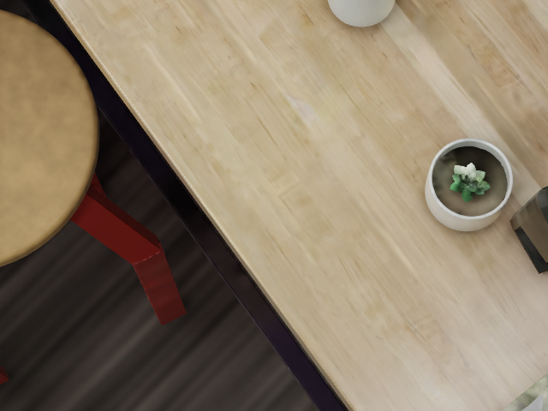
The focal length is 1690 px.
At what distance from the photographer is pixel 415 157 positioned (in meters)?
1.68

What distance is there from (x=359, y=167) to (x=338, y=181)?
0.082 feet

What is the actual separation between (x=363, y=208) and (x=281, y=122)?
121mm

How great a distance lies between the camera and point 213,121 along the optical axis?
1689 millimetres

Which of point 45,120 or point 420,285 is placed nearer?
point 420,285

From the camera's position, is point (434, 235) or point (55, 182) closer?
point (434, 235)

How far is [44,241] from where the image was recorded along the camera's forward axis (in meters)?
2.01

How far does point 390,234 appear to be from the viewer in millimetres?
1659

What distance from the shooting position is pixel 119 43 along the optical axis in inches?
67.32

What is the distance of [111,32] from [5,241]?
1.278 ft

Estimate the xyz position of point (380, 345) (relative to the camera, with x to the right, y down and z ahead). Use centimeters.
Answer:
(10.3, 13.6, 163.3)

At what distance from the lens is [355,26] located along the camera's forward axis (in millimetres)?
1709

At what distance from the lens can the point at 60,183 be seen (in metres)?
2.01

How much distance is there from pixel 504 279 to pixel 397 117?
194mm

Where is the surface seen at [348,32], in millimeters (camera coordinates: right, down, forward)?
(75, -175, 1709)

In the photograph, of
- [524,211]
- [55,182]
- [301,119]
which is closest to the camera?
[524,211]

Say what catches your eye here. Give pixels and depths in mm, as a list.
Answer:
- small white pot [482,181]: 1624 mm

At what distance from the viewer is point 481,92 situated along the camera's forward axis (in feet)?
5.55
